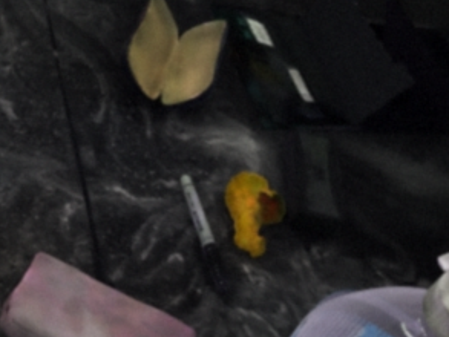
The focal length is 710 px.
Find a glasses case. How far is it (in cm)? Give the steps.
Position in the image: (193, 72)
Edge pixels: (128, 37), (217, 73)
Span in the image = √((217 − 128)² + (73 − 37)²) = 96 px
Physical span ≈ 10.0 cm
Depth = focal length × physical span ÷ span in the image = 710 × 10.0 ÷ 96 = 74.0 cm
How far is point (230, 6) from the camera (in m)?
0.922
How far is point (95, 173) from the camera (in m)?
0.675
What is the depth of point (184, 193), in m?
0.685
